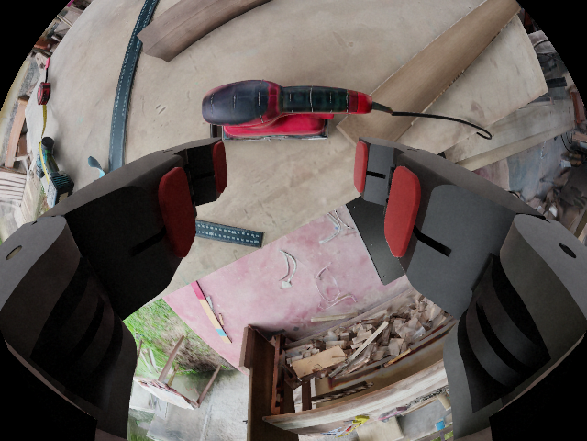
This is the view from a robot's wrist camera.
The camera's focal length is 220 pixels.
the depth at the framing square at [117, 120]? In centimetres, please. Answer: around 34.6 centimetres
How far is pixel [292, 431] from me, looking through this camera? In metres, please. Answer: around 0.988 metres
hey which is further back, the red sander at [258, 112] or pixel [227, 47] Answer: pixel [227, 47]
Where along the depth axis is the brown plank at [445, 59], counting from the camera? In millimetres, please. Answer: around 281 millimetres
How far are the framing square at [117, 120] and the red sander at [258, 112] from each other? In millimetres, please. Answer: around 396 millimetres
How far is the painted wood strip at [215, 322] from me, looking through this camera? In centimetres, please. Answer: around 157.7 centimetres
